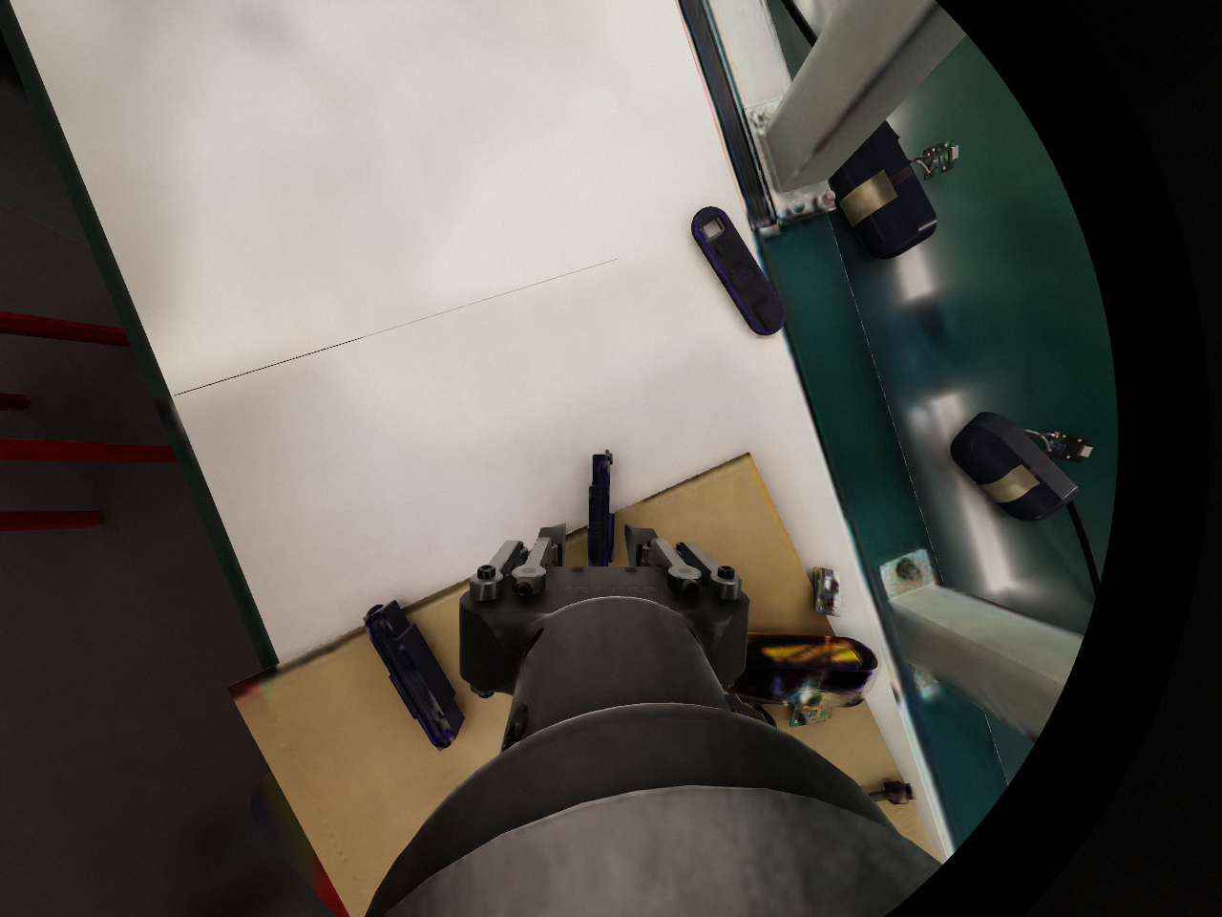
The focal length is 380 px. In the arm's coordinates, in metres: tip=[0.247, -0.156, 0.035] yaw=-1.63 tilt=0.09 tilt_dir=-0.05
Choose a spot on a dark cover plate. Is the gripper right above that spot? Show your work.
Dark cover plate: at (727, 258)
Where the gripper would land: (594, 526)
Error right in the image ≈ 0.084 m
Error up in the image ≈ 0.180 m
Image right, in the arm's axes = (cos(yaw), sin(yaw)) = (cos(-1.63), sin(-1.63)) = (-0.059, -0.998)
Image up, in the arm's axes = (-sin(yaw), cos(yaw)) = (0.998, -0.059)
Move = error right × image right + error up × image up = 0.084 × (-0.059, -0.998) + 0.180 × (0.998, -0.059) = (0.175, -0.094) m
Goal = tip + move = (0.247, -0.156) + (0.175, -0.094) = (0.422, -0.250) m
Length of the move = √(0.175² + (-0.094)²) = 0.199 m
Lined up (within 0.02 m)? 0.199 ≥ 0.02, so no
